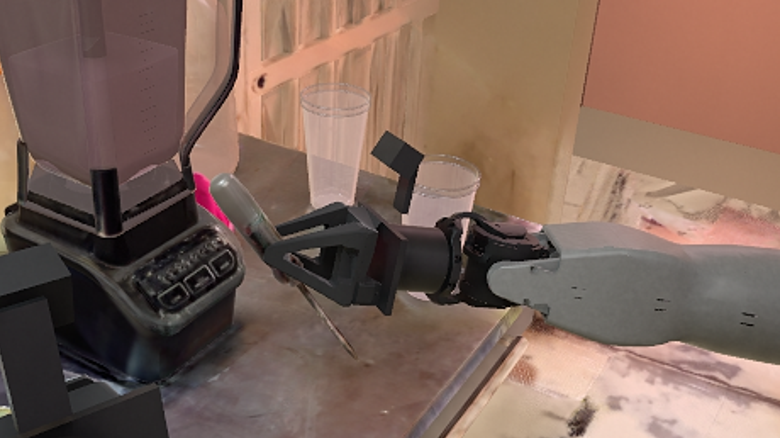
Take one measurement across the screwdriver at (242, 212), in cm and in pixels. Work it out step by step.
Real span ≈ 6.9 cm
Edges: (216, 176), (268, 246)
Span in the image = √((268 − 216)² + (246 − 176)²) = 87 px
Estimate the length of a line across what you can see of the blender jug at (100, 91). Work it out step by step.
Real span ≈ 20.8 cm
Edges: (8, 93), (230, 90)
Span in the image = √((230 − 8)² + (93 − 90)²) = 222 px
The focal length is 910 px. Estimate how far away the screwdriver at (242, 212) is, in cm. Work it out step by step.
Depth = focal length × real span / span in the image = 910 × 6.9 / 87 = 72.2 cm
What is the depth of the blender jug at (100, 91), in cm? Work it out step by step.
Depth = focal length × real span / span in the image = 910 × 20.8 / 222 = 85.3 cm
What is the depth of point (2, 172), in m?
1.061
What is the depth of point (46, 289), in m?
0.339
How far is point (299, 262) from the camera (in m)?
0.737
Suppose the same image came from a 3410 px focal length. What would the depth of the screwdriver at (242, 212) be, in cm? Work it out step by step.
Depth = focal length × real span / span in the image = 3410 × 6.9 / 87 = 270.4 cm
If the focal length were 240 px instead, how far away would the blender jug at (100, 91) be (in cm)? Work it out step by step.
Depth = focal length × real span / span in the image = 240 × 20.8 / 222 = 22.5 cm
